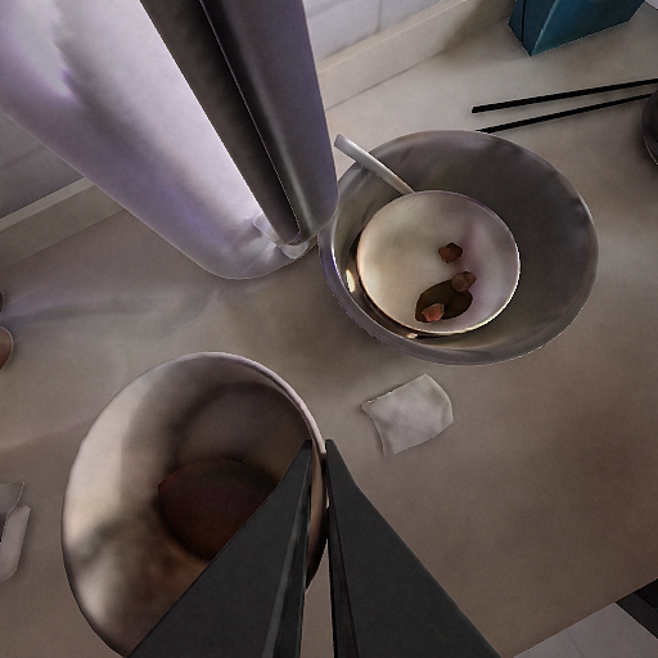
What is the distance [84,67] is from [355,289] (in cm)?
20.7

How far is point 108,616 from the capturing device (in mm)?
81

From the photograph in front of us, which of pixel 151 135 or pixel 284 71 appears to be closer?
pixel 284 71

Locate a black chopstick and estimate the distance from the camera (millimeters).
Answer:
[555,95], 270 millimeters

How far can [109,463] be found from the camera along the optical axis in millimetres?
102

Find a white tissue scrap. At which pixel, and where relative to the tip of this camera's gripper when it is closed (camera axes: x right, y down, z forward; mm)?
[427, 406], offset (98, 20, 113)

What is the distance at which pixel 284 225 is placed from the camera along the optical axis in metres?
0.109

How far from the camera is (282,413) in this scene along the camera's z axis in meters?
0.131

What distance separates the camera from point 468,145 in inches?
7.98

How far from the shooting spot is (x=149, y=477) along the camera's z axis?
118 millimetres

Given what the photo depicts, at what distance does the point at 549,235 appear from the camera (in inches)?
7.60

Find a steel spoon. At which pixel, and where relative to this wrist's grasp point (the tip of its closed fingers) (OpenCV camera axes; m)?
(393, 179), offset (0.065, -0.193, 0.109)

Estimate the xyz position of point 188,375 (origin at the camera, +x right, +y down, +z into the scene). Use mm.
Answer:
(-70, 23, 110)

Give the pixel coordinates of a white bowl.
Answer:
[409, 256]

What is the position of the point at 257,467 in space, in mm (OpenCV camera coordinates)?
(-40, 78, 125)

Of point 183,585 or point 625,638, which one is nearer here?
point 183,585

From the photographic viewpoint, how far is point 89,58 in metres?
0.080

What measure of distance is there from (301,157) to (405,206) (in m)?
0.164

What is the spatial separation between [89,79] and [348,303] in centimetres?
16.0

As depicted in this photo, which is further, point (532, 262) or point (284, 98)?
point (532, 262)

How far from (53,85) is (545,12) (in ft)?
1.594
